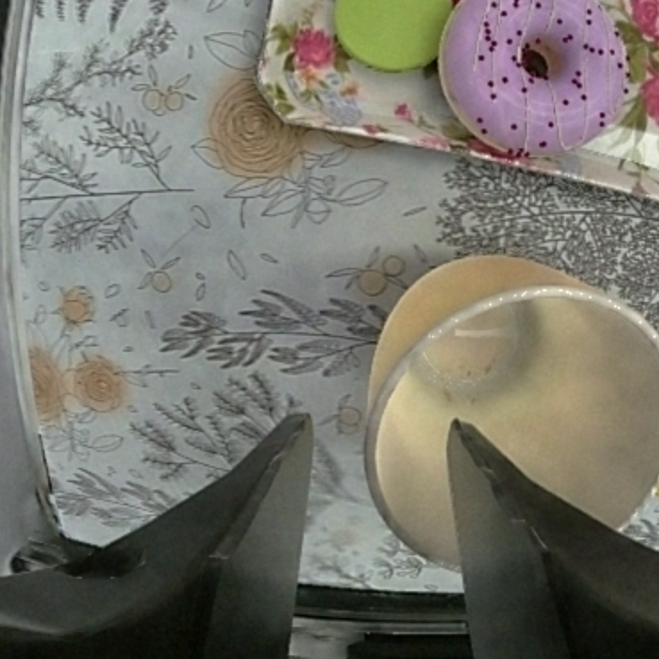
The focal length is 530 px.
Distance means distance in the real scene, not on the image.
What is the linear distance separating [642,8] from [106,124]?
234 millimetres

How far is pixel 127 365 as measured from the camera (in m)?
0.23

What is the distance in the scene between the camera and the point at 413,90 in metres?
0.18

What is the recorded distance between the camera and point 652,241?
195mm

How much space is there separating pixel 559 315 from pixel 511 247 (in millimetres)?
39

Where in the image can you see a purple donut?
[509, 18]

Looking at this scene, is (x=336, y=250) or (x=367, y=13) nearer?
(x=367, y=13)

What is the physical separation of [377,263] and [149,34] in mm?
138

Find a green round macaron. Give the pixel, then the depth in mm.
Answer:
(392, 2), 168 mm

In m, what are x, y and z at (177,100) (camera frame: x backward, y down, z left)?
(-0.197, -0.092, 0.064)

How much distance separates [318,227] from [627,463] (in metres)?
0.14

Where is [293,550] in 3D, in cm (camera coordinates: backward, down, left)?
(-10.5, 4.7, 0.8)

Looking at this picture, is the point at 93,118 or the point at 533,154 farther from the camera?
the point at 93,118

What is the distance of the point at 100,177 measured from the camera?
209 mm

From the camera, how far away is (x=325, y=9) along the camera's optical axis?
0.584 feet

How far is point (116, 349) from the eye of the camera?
231mm

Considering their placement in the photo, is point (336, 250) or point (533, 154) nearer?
point (533, 154)

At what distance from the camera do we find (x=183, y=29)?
0.617 ft

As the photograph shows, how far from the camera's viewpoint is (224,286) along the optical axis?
8.57 inches
